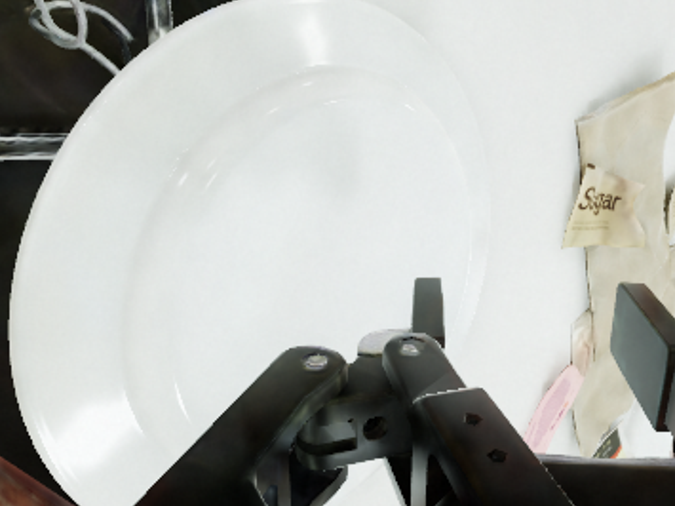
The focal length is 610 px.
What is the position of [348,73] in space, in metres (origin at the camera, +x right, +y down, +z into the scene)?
(0.004, -0.057, 0.189)

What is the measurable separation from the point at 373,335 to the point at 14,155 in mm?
770

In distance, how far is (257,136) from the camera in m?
0.169

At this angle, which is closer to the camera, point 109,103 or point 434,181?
point 109,103

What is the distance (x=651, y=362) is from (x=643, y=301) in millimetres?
17

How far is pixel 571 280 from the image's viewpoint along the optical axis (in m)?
0.346

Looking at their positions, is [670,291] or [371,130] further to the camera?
[670,291]

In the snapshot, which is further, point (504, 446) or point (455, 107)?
point (455, 107)

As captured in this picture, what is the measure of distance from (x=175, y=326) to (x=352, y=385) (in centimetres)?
6.5

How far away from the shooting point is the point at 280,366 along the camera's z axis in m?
0.117

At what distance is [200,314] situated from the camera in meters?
0.171

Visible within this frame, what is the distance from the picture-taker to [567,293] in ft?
1.136

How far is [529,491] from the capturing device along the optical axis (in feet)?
0.256

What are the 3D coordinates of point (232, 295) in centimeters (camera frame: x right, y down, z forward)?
(-2.8, 1.2, 17.6)

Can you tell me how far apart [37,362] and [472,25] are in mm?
189

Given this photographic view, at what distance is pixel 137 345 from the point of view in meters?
0.166

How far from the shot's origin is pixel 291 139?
0.175m

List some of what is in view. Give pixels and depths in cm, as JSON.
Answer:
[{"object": "brown sugar packet", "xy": [599, 193], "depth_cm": 32.6}, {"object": "pink packet", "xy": [552, 398], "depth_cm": 35.2}]
